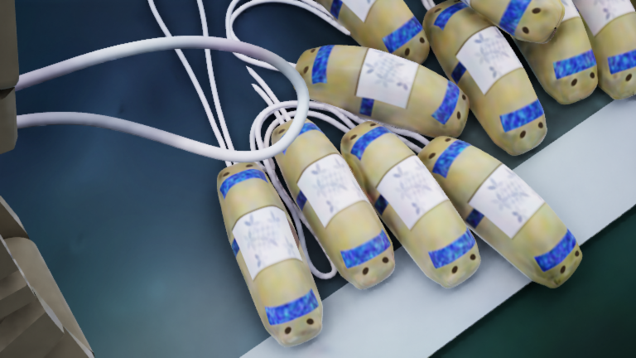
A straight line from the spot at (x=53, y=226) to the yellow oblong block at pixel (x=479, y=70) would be 22.2 centimetres long.
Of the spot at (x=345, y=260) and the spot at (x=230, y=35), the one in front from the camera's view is the spot at (x=345, y=260).
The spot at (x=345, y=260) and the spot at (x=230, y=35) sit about 14.3 centimetres from each other.
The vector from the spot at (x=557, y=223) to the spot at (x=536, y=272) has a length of 2.6 centimetres.
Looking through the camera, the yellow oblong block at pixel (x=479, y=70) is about 37.7 centimetres away.
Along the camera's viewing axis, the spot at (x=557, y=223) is 34.6 centimetres out.
